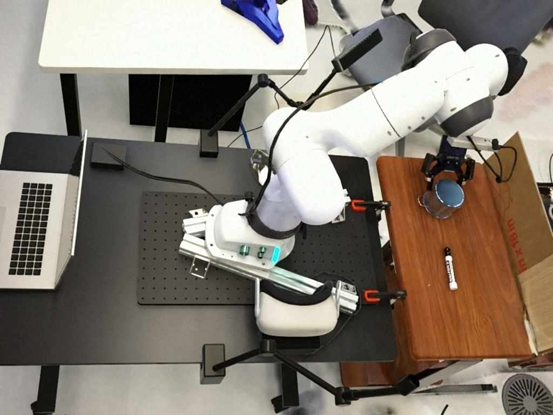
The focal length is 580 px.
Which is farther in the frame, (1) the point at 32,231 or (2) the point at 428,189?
(2) the point at 428,189

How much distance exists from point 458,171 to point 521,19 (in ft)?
2.844

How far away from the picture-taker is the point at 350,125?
1075mm

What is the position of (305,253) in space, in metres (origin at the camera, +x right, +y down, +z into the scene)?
(0.077, 0.121, 1.521)

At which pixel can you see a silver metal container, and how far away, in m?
(442, 200), 1.604 m

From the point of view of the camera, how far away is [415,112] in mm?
1049

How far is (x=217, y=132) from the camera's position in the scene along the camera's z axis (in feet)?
5.304

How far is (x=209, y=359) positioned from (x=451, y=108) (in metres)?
0.751

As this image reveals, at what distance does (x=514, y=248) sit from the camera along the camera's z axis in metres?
1.648

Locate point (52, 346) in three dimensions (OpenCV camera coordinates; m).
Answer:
(-0.496, 0.308, 1.288)

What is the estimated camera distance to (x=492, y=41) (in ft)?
7.388

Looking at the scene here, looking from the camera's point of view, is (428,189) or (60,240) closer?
(60,240)

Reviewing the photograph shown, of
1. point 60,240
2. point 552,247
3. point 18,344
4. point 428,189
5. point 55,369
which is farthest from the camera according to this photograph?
point 55,369

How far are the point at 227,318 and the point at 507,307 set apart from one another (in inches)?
30.12

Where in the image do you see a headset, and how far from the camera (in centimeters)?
[303, 317], 127.5 centimeters

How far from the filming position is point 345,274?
4.983 feet

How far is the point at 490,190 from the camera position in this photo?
177.2cm

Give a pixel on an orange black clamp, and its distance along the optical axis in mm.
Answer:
(361, 205), 1617 mm

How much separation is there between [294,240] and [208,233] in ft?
0.697

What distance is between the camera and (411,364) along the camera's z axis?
85.80 inches
